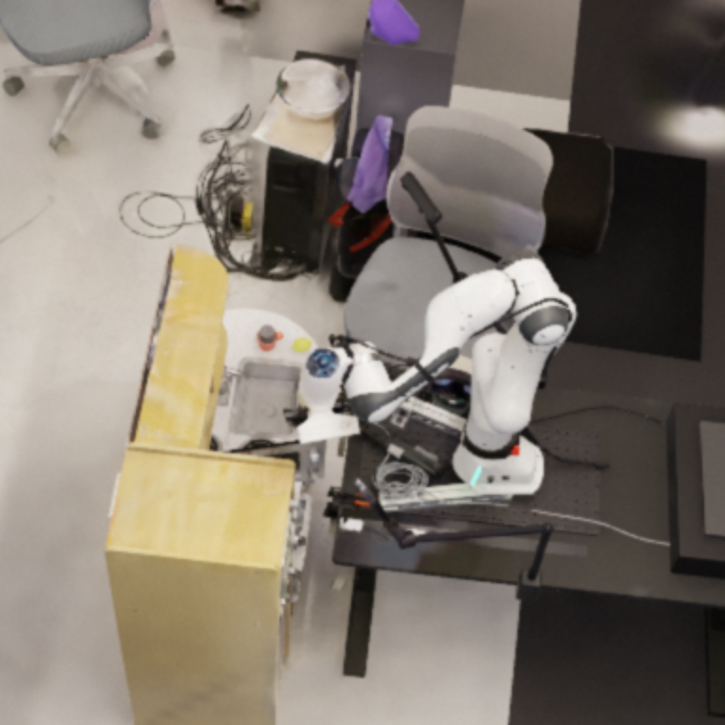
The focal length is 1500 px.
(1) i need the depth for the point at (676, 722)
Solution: 4.14 metres.
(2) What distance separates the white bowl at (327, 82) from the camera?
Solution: 4.76 metres.
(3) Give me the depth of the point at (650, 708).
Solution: 4.16 metres.
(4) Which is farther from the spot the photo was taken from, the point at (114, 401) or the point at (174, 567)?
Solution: The point at (114, 401).
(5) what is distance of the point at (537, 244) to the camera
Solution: 4.38 metres.
